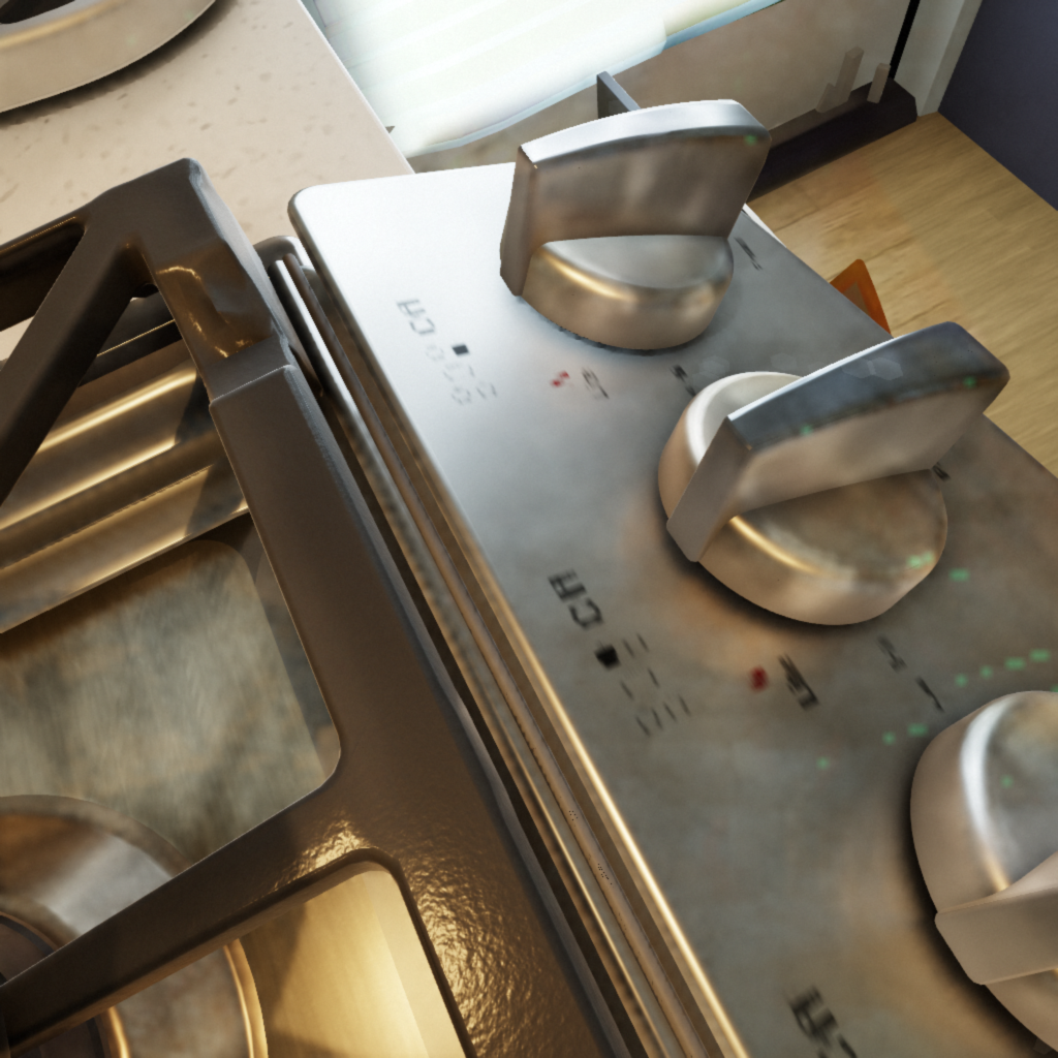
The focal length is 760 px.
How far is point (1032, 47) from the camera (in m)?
1.20
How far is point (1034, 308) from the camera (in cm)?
121.7
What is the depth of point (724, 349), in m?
0.17
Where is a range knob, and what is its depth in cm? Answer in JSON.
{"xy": [753, 475], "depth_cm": 11.4}
